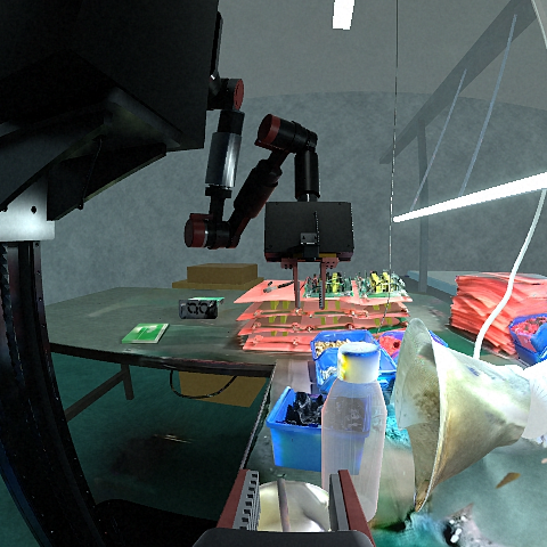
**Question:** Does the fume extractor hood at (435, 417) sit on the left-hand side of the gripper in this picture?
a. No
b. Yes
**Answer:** a

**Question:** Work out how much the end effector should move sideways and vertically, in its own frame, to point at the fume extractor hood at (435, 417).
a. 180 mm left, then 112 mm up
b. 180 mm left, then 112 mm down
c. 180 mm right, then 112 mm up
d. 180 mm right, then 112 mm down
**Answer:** d

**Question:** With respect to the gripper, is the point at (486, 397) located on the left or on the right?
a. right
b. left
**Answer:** a

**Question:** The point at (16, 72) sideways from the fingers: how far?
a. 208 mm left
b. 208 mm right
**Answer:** a

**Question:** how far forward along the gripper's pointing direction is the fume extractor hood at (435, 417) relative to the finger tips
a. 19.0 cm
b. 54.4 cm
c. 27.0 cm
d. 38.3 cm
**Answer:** c

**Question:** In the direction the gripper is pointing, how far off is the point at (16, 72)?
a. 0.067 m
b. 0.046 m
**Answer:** b

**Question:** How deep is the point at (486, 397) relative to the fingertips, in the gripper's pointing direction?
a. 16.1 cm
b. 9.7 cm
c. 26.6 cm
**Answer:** a

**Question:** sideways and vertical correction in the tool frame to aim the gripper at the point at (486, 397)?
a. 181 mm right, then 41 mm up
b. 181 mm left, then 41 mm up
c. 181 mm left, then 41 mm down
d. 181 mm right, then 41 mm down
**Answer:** d

